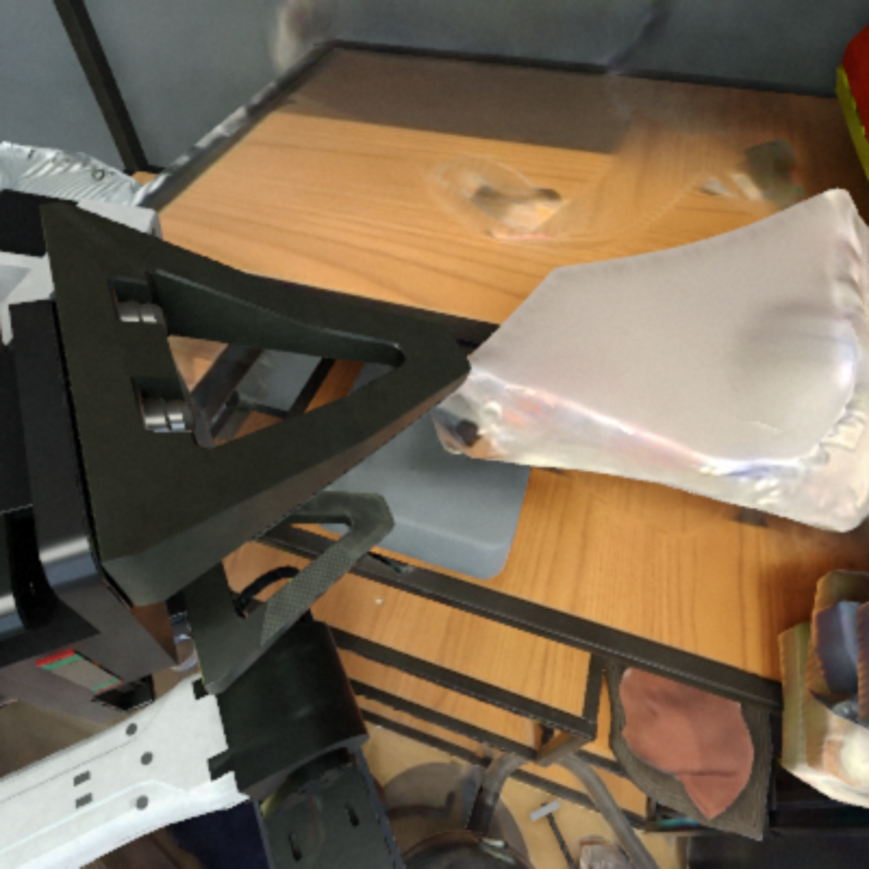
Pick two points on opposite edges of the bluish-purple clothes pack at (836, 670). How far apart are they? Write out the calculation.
Physical size: about 7.6 cm
Edge pixels: (832, 604), (840, 716)
Apparent size = sqrt((840 - 832)^2 + (716 - 604)^2) = 112 px
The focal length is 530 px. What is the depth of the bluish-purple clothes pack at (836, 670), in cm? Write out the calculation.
Depth = focal length * physical size / apparent size = 530 * 7.6 / 112 = 36.0 cm
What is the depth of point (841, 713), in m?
0.342
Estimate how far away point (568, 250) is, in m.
0.277
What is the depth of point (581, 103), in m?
0.383
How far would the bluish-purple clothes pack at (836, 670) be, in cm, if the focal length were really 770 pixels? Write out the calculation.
Depth = focal length * physical size / apparent size = 770 * 7.6 / 112 = 52.2 cm
